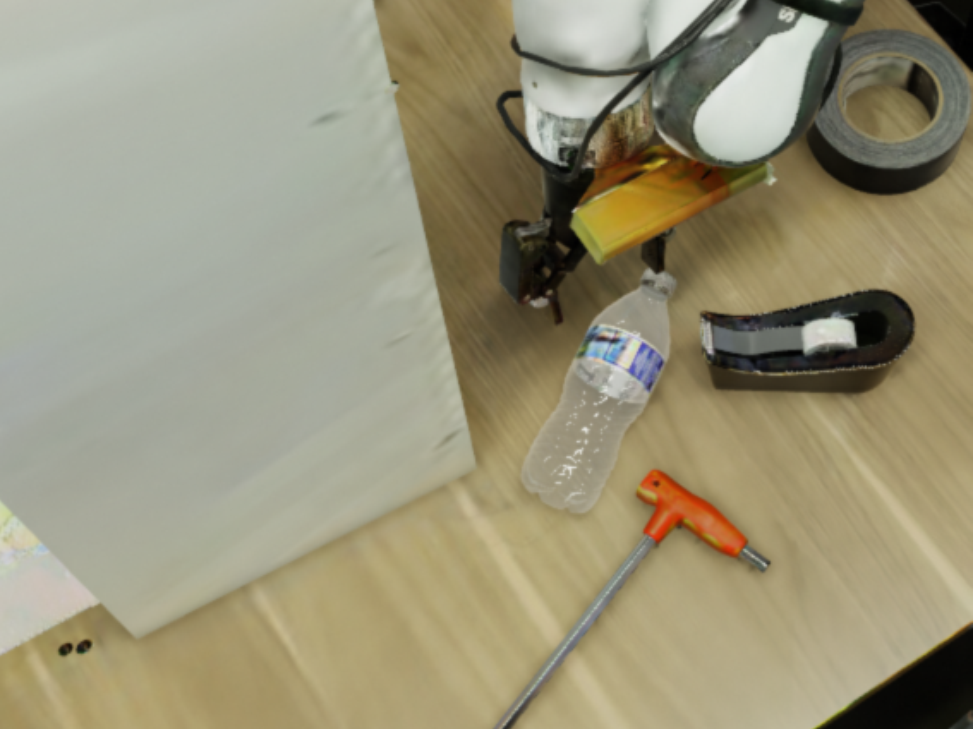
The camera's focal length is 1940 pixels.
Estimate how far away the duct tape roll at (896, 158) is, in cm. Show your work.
Actual span ≈ 13.6 cm
Opposite edges: (862, 191), (923, 36)
Apparent span = √((923 - 862)² + (191 - 36)²) = 167 px
Distance from the camera = focal length · actual span / apparent span = 1940 · 13.6 / 167 = 158.0 cm
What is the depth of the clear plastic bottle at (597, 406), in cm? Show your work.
Actual span ≈ 19.4 cm
Opposite edges: (548, 504), (659, 283)
Apparent span = √((659 - 548)² + (504 - 283)²) = 247 px
Distance from the camera = focal length · actual span / apparent span = 1940 · 19.4 / 247 = 152.4 cm
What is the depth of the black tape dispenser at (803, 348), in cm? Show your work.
Actual span ≈ 15.7 cm
Opposite edges: (705, 362), (914, 334)
Apparent span = √((914 - 705)² + (362 - 334)²) = 211 px
Distance from the camera = focal length · actual span / apparent span = 1940 · 15.7 / 211 = 144.4 cm
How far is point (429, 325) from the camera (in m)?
1.24
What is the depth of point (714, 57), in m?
1.15
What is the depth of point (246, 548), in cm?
142.9
